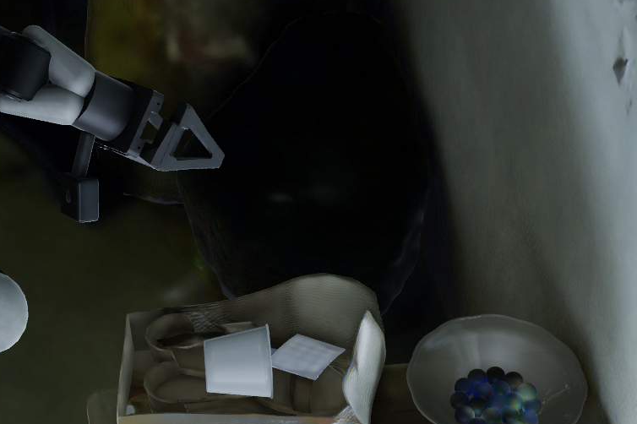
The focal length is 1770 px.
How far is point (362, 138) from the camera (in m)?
2.65
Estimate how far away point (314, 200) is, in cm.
263.9
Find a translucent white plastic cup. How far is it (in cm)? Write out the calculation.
Location: (236, 375)
Opposite edges: (205, 365), (271, 360)
Size in pixels = sqrt((271 - 205)^2 + (365 - 360)^2) = 66 px
Physical size ≈ 7.7 cm
Distance from the camera = focal length * physical size / size in pixels = 1770 * 7.7 / 66 = 206.5 cm
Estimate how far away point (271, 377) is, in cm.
201.0
